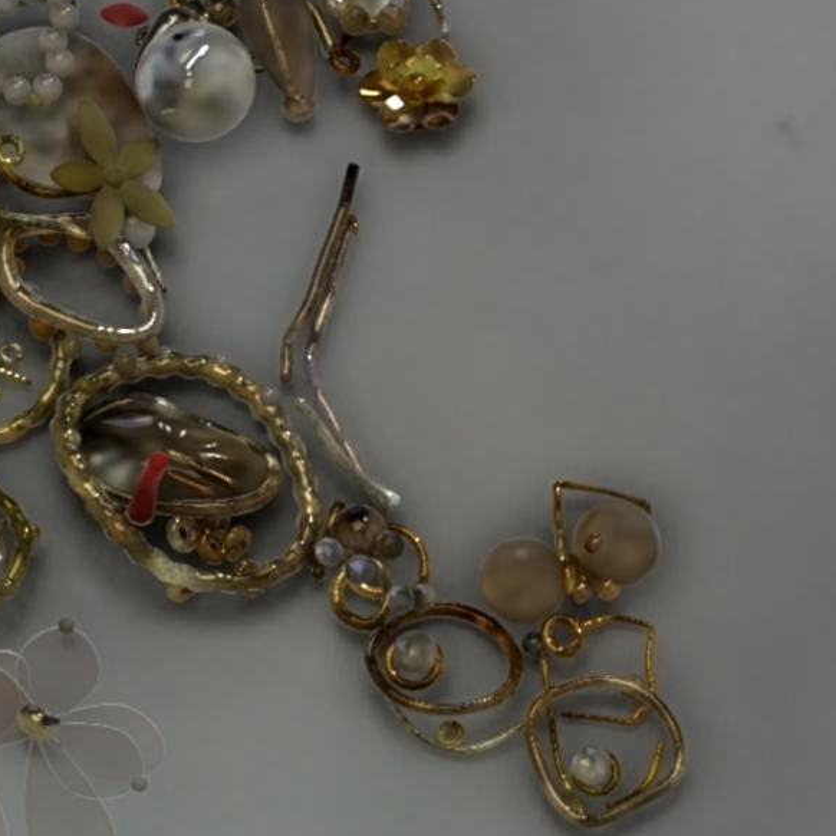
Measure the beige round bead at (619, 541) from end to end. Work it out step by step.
Actual size ≈ 1.3 cm
Edges: (554, 541), (660, 541)
Size in pixels = 660 − 554 = 106 px
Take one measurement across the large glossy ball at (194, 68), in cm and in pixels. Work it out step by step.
Actual size ≈ 1.6 cm
Edges: (146, 116), (230, 33)
Size in pixels = √((230 − 146)² + (116 − 33)²) = 118 px
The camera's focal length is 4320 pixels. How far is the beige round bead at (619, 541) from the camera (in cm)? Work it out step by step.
Distance from the camera = focal length × actual size / size in pixels = 4320 × 1.3 / 106 = 53.0 cm
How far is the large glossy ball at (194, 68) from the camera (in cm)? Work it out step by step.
Distance from the camera = focal length × actual size / size in pixels = 4320 × 1.6 / 118 = 58.6 cm
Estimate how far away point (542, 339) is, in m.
0.57
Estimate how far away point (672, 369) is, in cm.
56.8
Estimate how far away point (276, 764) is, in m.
0.55
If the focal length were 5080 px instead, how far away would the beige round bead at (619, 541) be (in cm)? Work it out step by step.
Distance from the camera = focal length × actual size / size in pixels = 5080 × 1.3 / 106 = 62.3 cm
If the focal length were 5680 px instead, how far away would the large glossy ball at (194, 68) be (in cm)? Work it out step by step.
Distance from the camera = focal length × actual size / size in pixels = 5680 × 1.6 / 118 = 77.0 cm
